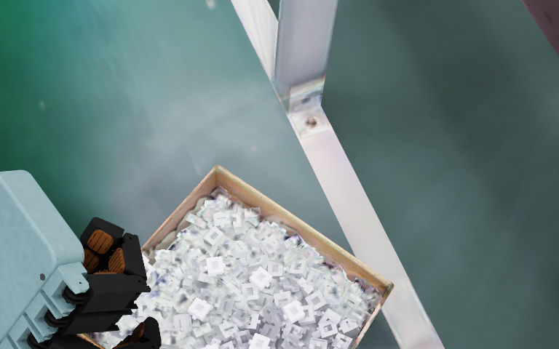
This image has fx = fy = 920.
What's the z-distance of the point at [295, 243] from the camera?

Around 860 mm.

i need the depth for the grey upright post at [308, 68]

Around 928 mm.

quick q: the point at [80, 83] under 500 mm from the cam?

No.

Let me know the depth of the point at [26, 1].

Around 1055 mm.

Looking at this photo, what's the depth of the point at [448, 292]?

Around 920 mm.

